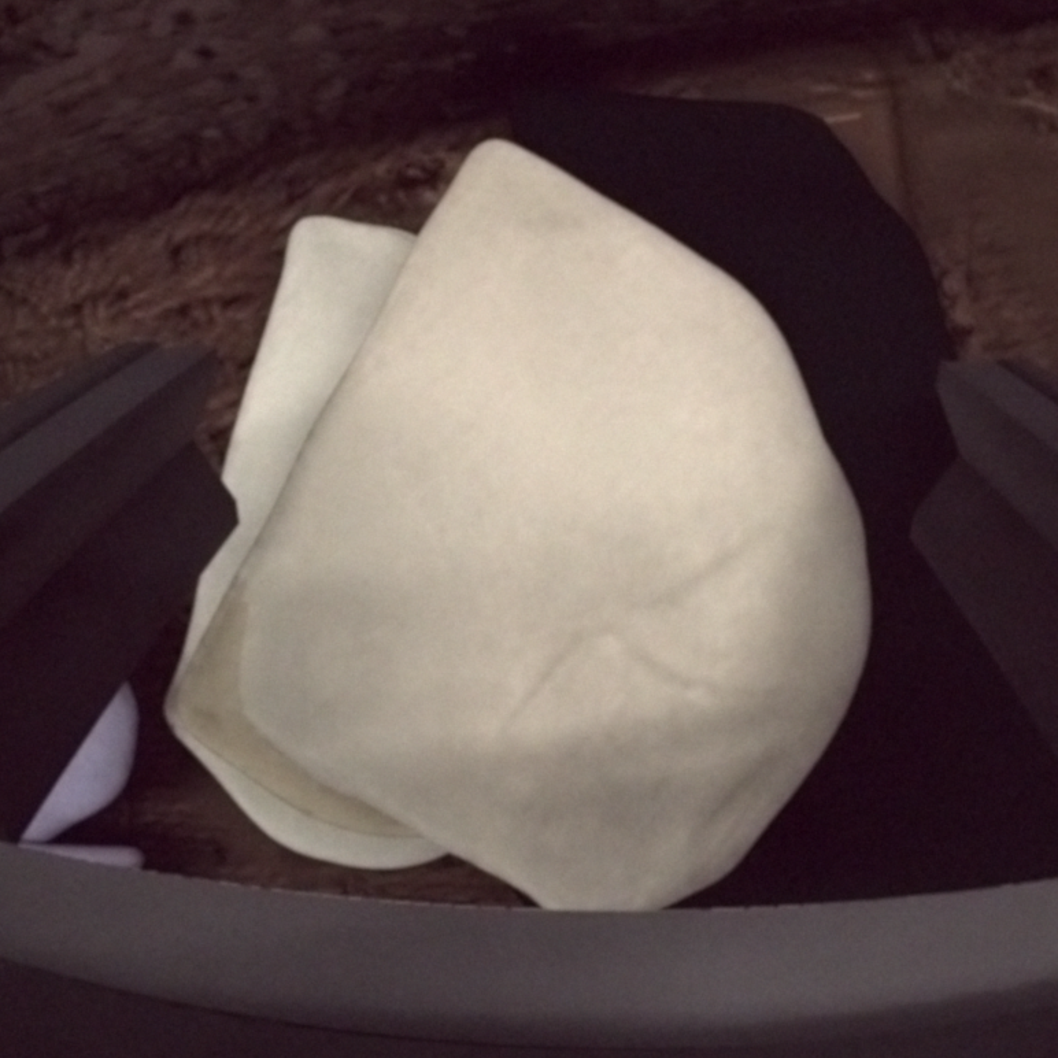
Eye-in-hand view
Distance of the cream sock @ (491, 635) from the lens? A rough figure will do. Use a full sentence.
Measured from the camera, the cream sock @ (491, 635) is 11 cm away.
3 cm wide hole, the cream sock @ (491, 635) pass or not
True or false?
False
